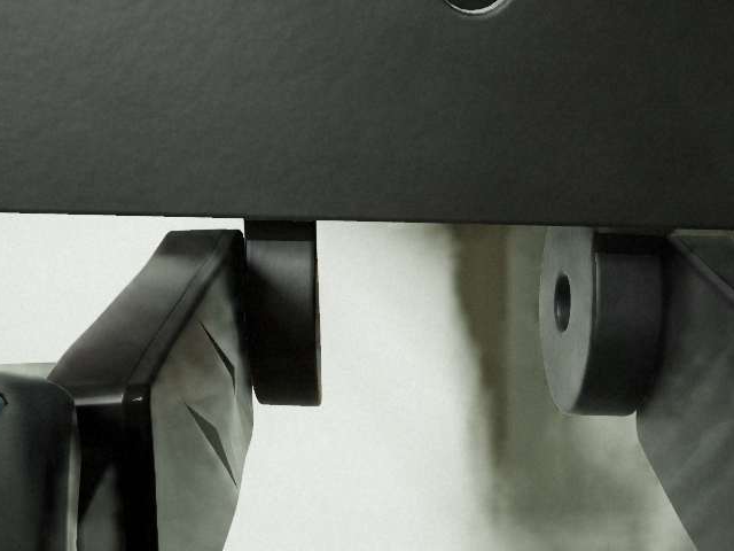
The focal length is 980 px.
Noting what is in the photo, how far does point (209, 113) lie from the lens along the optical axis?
0.07m

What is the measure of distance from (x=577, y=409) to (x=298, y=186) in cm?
3.8

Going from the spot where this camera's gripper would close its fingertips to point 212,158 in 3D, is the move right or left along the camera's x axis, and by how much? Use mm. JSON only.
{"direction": "left", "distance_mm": 19}

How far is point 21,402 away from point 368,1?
1.45 inches

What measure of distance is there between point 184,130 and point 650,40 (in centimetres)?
3.5

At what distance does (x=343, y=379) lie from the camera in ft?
0.51

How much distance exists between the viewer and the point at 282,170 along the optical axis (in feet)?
0.24

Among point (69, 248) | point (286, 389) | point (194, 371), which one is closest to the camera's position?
point (194, 371)

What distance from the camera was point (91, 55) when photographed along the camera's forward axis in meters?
0.07

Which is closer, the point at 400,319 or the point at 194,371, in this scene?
the point at 194,371

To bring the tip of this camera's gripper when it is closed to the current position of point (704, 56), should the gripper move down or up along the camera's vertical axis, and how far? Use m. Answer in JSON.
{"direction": "up", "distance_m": 0.020}

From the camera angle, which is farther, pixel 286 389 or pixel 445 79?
pixel 286 389

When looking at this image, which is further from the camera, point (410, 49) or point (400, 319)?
point (400, 319)

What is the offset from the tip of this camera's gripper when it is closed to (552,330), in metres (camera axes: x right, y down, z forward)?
(0.012, 0.001, 0.007)

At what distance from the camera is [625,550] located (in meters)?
0.16

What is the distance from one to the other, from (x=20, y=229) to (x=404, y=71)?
9.5 centimetres

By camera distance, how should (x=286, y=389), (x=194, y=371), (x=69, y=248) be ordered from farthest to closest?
(x=69, y=248), (x=286, y=389), (x=194, y=371)

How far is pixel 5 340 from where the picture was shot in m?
0.15

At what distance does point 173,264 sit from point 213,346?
0.036ft

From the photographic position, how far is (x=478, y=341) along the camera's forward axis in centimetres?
15.3

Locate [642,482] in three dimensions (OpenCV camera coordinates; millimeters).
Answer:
(45, 34, 160)

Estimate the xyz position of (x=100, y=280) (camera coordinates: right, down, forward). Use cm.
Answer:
(-4.1, 0.1, 15.1)

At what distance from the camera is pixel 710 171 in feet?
0.24

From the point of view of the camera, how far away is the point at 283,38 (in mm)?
70

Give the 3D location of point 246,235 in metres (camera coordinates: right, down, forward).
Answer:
(-0.011, -0.003, 0.087)

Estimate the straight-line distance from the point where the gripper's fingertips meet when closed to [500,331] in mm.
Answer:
58

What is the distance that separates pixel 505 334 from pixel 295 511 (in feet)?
0.15
